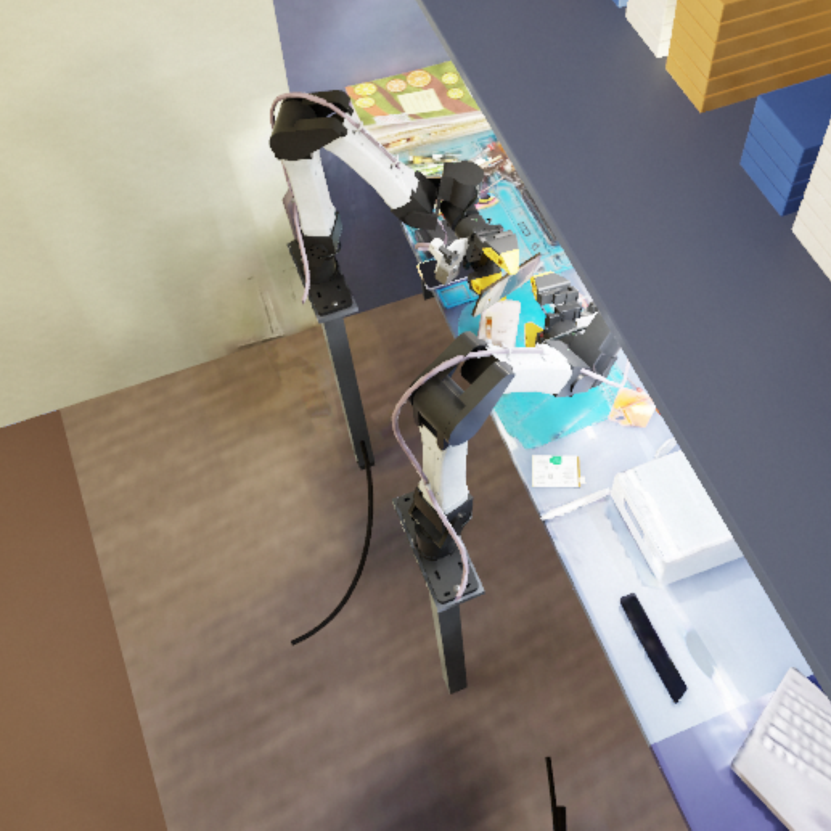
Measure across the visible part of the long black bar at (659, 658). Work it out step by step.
Real span ~ 17.1 cm
Edge pixels: (625, 595), (681, 697)
Span in pixels = sqrt((681 - 625)**2 + (697 - 595)**2) = 116 px
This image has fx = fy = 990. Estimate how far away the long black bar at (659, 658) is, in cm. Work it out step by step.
Depth = focal length * real span / span in pixels = 990 * 17.1 / 116 = 145.9 cm
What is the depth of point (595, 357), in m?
1.493
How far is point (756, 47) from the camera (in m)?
1.117
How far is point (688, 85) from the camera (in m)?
1.175
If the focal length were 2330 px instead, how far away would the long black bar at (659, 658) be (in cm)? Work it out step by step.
Depth = focal length * real span / span in pixels = 2330 * 17.1 / 116 = 343.5 cm
